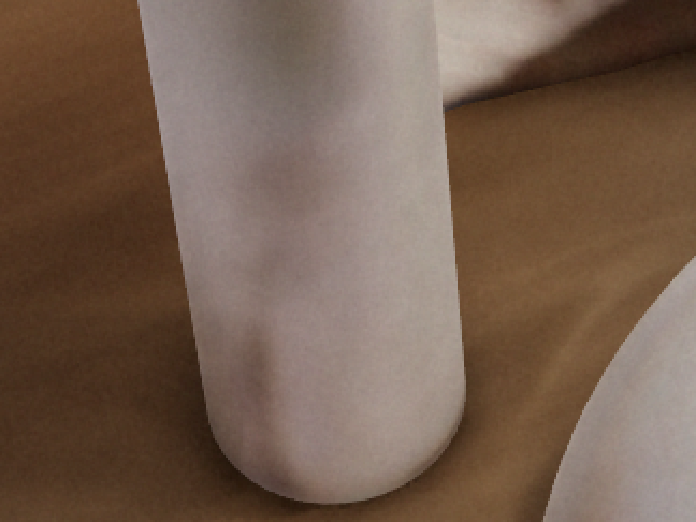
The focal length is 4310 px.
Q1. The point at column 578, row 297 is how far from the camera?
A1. 920 mm.

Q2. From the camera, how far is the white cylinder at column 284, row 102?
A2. 785 mm.

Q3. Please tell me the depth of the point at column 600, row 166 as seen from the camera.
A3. 941 mm.

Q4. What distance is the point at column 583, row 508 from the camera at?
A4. 823 mm.

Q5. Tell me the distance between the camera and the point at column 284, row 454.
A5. 880 mm.

